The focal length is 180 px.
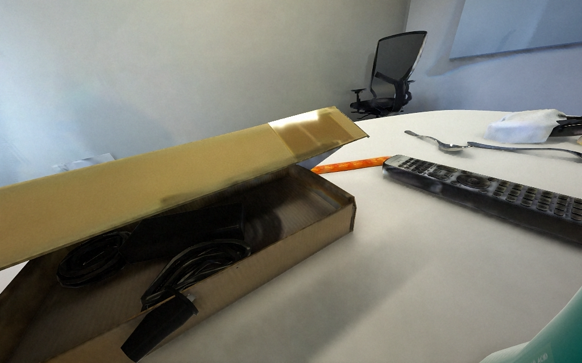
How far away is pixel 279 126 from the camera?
4.93 inches

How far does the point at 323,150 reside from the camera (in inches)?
4.55

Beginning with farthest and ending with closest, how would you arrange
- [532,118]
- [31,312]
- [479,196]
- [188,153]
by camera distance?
[532,118], [479,196], [31,312], [188,153]

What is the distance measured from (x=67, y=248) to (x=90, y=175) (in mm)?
159

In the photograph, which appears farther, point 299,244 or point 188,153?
point 299,244

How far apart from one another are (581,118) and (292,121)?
1.987ft

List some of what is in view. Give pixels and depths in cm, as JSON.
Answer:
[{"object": "orange strip", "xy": [334, 169], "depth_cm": 30.9}, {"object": "metal utensil", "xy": [489, 146], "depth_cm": 32.7}, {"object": "laptop charger", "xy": [148, 236], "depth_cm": 15.5}, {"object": "metal spoon", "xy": [447, 146], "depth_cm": 34.5}, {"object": "black remote control", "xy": [523, 204], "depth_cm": 16.9}]

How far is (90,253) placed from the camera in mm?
166

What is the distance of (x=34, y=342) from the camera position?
111 mm

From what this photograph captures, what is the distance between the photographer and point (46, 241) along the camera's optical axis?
66 millimetres

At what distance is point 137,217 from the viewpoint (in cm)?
7.6

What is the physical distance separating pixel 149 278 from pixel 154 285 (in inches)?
1.43

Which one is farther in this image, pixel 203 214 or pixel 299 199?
pixel 299 199

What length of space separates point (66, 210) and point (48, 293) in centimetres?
14.0

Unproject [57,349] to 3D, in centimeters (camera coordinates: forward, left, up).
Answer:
(10.7, 14.0, -10.0)

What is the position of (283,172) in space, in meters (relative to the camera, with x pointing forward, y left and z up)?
(0.264, 0.010, 0.013)

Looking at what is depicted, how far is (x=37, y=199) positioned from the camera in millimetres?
75

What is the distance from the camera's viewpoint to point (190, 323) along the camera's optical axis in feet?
0.406
